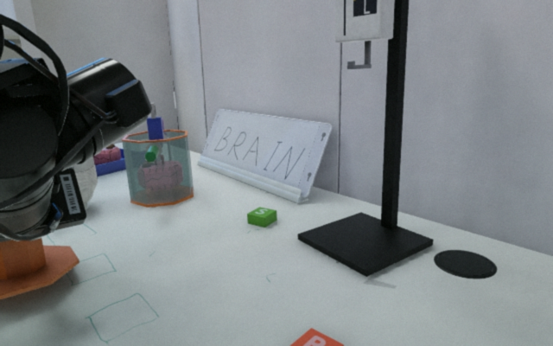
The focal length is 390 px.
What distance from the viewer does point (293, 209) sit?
57.3cm

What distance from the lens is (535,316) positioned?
32.2 centimetres

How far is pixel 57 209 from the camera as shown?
0.316 m

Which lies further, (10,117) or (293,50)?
(293,50)

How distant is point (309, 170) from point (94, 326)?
368 mm

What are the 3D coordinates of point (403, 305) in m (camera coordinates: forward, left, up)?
(0.341, -0.112, -0.116)

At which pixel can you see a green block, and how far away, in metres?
(266, 220), 0.513 metres

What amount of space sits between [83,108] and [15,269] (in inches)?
8.12

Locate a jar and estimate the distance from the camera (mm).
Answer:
(174, 175), 601 mm

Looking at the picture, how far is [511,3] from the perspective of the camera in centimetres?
41.5

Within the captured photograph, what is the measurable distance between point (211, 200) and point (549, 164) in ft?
1.483

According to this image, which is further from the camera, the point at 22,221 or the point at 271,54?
the point at 271,54

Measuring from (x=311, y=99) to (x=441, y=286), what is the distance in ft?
1.230

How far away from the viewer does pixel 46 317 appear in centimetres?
34.4

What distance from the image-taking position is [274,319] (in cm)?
32.9

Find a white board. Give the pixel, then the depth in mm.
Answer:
(249,152), 733 mm

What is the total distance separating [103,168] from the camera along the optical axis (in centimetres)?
78.9

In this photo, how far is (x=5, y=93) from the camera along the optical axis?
23.5 centimetres

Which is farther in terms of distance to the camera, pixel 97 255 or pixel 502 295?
pixel 97 255

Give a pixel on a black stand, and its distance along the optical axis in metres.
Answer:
[375, 240], 0.446 metres

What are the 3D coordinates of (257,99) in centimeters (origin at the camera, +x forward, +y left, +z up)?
(75.8, 3.8, 14.4)
